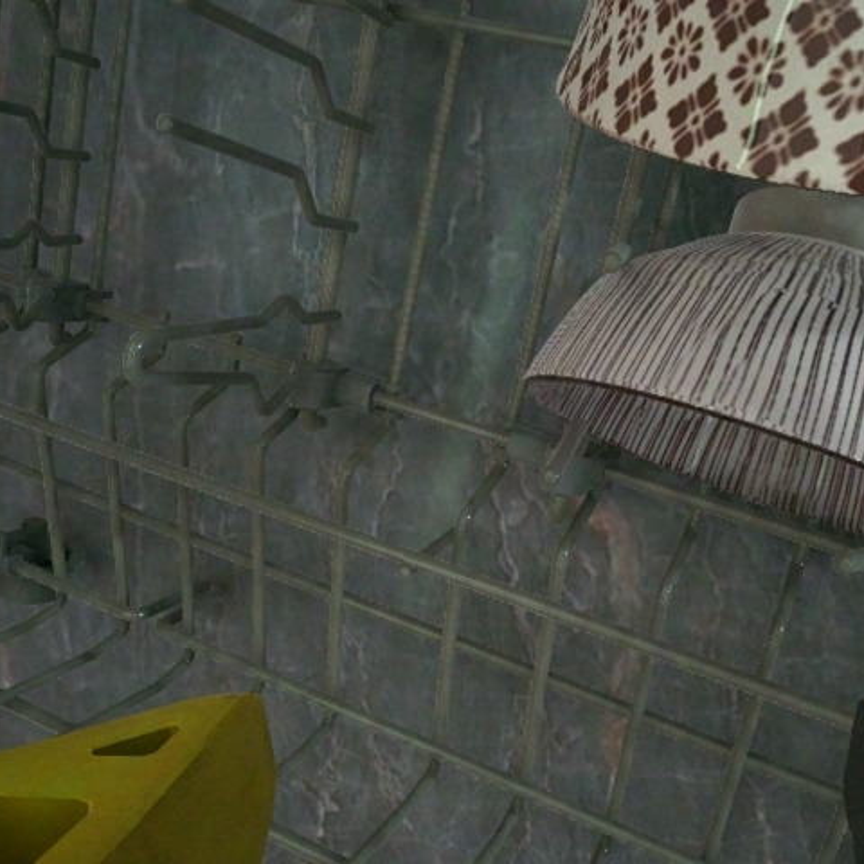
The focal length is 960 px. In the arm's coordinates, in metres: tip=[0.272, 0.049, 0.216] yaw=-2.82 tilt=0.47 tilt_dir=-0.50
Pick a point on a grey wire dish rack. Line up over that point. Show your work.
Grey wire dish rack: at (578, 470)
Where the gripper would land: (790, 438)
Error right in the image: about -0.051 m
Error up in the image: about -0.007 m
Image right, in the arm's axes = (cos(yaw), sin(yaw)) = (cos(-2.82), sin(-2.82)) = (-0.949, -0.316)
Image up, in the arm's axes = (-sin(yaw), cos(yaw)) = (0.316, -0.949)
Move = error right * image right + error up * image up = -0.051 * (-0.949, -0.316) + (-0.007) * (0.316, -0.949) = (0.046, 0.023) m
New position = tip + move = (0.272, 0.049) + (0.046, 0.023) = (0.318, 0.072) m
Length of the move = sqrt(0.046^2 + 0.023^2) = 0.051 m
Already lined up (within 0.02 m)? 0.051 >= 0.02, so no
